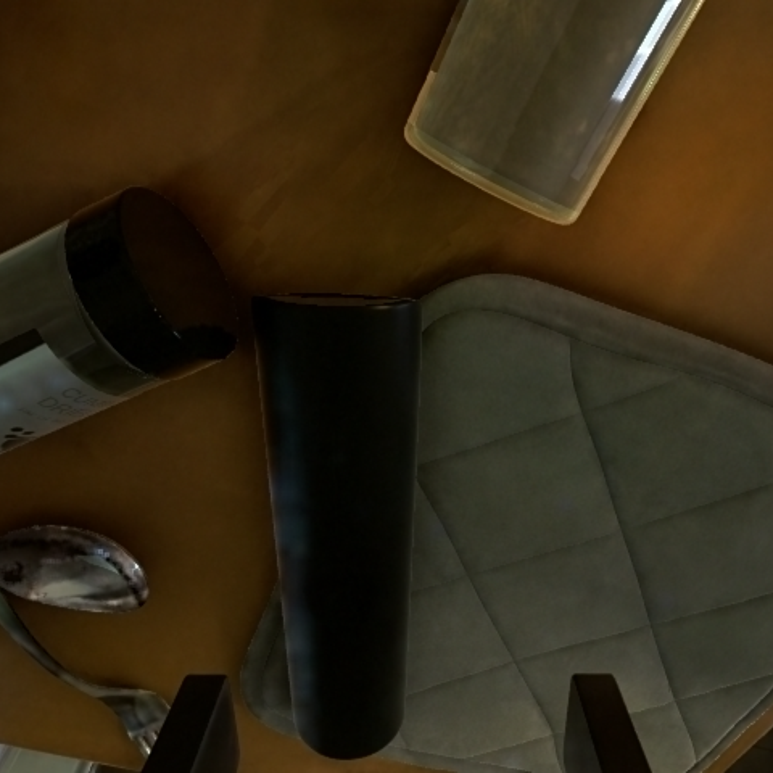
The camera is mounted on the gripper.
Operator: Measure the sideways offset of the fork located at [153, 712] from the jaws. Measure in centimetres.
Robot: Estimate: 10.4 centimetres left.
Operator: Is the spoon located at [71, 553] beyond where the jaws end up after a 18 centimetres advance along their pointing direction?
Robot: no
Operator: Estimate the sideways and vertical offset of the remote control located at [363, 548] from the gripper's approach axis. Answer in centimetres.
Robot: You'd move 1.2 centimetres left and 1.1 centimetres down.
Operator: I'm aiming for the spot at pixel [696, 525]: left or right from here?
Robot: It's right for the spot at pixel [696, 525].
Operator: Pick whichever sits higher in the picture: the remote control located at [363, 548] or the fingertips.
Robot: The remote control located at [363, 548] is higher in the picture.
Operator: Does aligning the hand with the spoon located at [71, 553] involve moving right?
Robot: no
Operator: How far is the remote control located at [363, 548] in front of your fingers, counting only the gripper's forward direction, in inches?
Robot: Approx. 2.4 inches.
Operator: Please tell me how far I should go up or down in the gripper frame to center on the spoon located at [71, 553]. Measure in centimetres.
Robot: The gripper should go 3.2 centimetres down.
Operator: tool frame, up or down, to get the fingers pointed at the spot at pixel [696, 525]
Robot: It's down in the gripper's frame.
